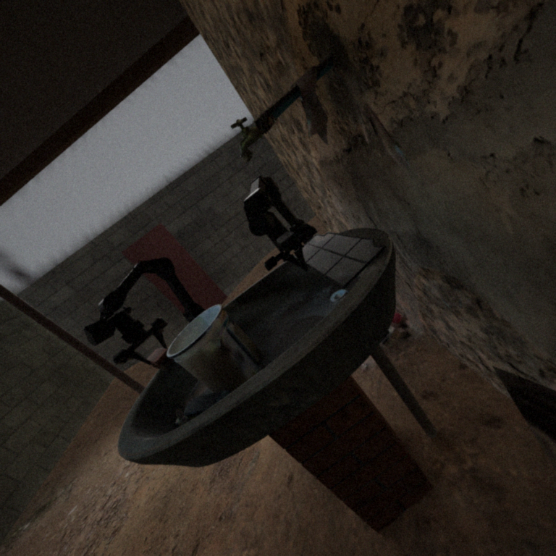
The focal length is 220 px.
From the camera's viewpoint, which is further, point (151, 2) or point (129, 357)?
point (151, 2)

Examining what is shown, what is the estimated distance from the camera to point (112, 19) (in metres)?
1.159

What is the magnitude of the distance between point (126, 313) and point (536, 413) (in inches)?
37.54

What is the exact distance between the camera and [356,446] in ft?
2.153

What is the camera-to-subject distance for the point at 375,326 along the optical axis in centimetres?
45.5

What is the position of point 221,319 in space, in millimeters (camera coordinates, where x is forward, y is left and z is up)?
(556, 141, -103)

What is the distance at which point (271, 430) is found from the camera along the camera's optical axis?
477 mm

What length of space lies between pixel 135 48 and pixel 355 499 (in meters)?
2.487

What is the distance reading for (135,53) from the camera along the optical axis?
1406mm

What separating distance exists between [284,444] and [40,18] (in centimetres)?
194.3

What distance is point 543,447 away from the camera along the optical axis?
0.116 metres

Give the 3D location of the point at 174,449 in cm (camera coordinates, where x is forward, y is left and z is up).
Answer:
(40.9, 18.8, -31.3)

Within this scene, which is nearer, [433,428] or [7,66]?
[433,428]

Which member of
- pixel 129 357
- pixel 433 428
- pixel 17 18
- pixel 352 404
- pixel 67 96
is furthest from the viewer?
pixel 67 96

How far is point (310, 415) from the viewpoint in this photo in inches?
23.45

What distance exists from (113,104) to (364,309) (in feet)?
6.760

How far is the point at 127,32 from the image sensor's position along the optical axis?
1.267 m
